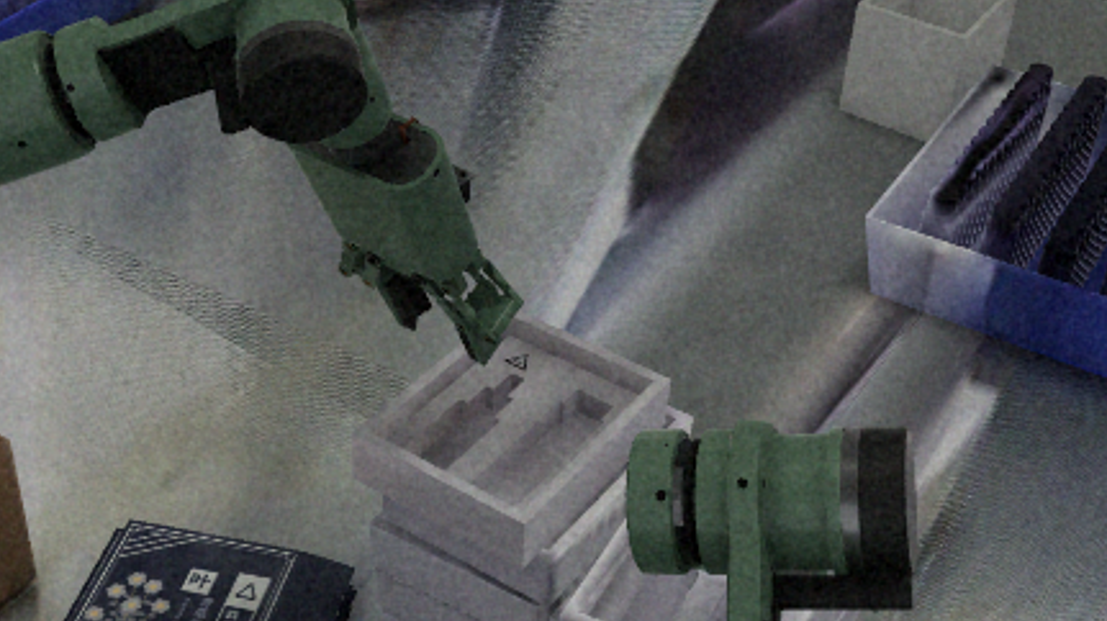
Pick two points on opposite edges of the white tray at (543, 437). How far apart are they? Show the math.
True size ≈ 14.2 cm
Opposite edges: (441, 359), (588, 502)
Size in the image = sqrt((588 - 441)^2 + (502 - 359)^2) = 205 px
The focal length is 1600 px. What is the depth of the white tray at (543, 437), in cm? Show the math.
Depth = focal length * true size / size in the image = 1600 * 14.2 / 205 = 110.8 cm
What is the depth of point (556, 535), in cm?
102.6
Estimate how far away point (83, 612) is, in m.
1.13
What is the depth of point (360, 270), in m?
1.00
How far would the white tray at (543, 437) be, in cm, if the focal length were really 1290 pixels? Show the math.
Depth = focal length * true size / size in the image = 1290 * 14.2 / 205 = 89.4 cm
